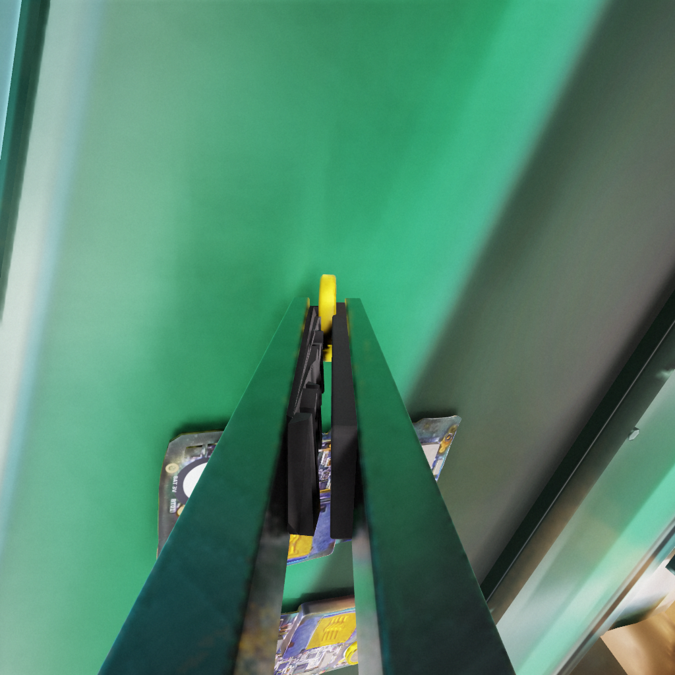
Is point (x=310, y=197) less than 2in away from where the picture was taken?
A: No
B: Yes
A
Point (x=649, y=259) — depth?
A: 14.1in
B: 3.8in
C: 7.3in
C
is the camera less than 2in away from point (x=35, y=108)
A: Yes
B: No
B
Who's closer to the camera, point (x=591, y=74) or point (x=72, y=145)?
A: point (x=591, y=74)
B: point (x=72, y=145)
B
Depth reading at point (x=470, y=114)?
A: 4.5in
B: 7.4in
A
How far back from the lens is point (x=212, y=216)?
A: 6.5in
B: 3.8in
B
